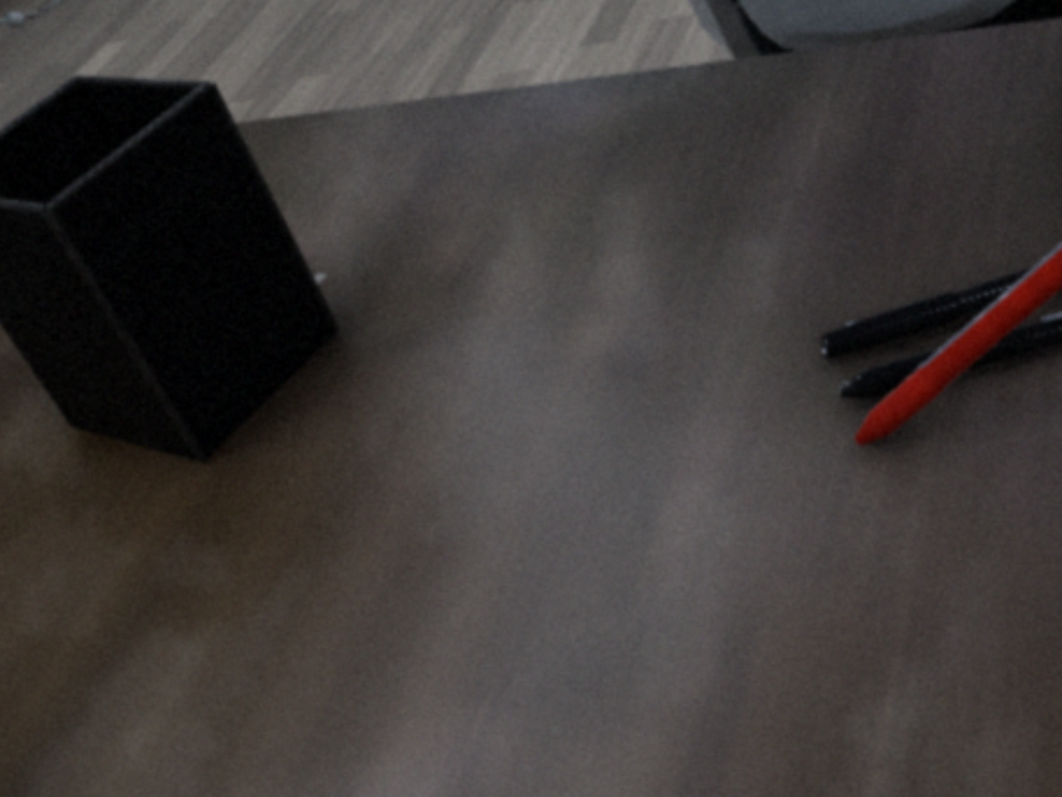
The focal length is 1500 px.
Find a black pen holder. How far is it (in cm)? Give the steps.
Pixel: (166, 300)
Opposite edges: (37, 102), (252, 415)
Apparent size = √((252 - 37)² + (415 - 102)²) = 380 px
Physical size ≈ 15.0 cm
Distance = focal length · physical size / apparent size = 1500 · 15.0 / 380 = 59.2 cm
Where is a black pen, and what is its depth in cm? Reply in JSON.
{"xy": [1058, 326], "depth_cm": 48.6}
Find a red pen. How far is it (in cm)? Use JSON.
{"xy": [893, 414], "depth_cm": 47.1}
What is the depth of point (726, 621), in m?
0.444
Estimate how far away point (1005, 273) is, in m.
0.531
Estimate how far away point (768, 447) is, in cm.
49.7
